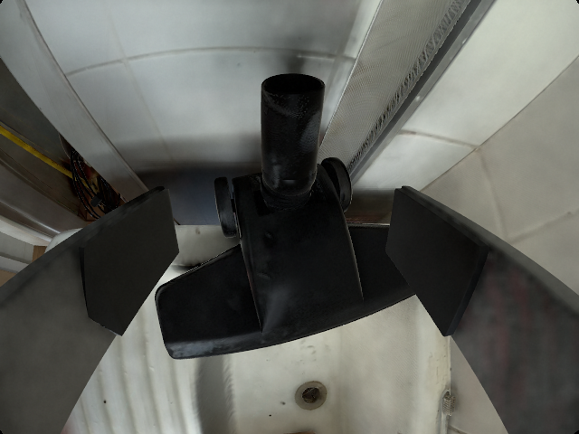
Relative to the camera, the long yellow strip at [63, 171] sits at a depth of 26.7 inches.
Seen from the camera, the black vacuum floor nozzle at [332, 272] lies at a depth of 7.1 inches.
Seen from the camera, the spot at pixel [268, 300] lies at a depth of 6.9 inches.
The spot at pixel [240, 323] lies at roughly 7.0 inches from the camera.
